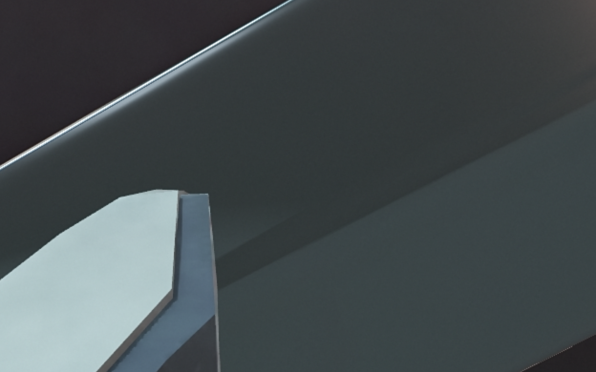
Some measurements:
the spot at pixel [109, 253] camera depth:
5.2 cm.
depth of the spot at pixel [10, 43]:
9.4 cm.
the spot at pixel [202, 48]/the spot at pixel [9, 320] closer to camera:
The spot at pixel [9, 320].
